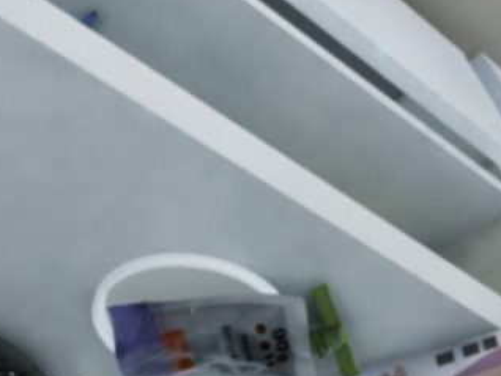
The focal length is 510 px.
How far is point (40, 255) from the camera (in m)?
0.284
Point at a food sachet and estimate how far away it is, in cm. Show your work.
Location: (218, 351)
Opposite edges: (115, 352), (346, 331)
Span in pixels = sqrt((346 - 115)^2 + (352 - 331)^2) = 232 px
True span: about 12.9 cm
Depth = focal length * true span / span in pixels = 510 * 12.9 / 232 = 28.4 cm
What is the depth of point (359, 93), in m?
0.414
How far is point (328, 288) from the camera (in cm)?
27.3
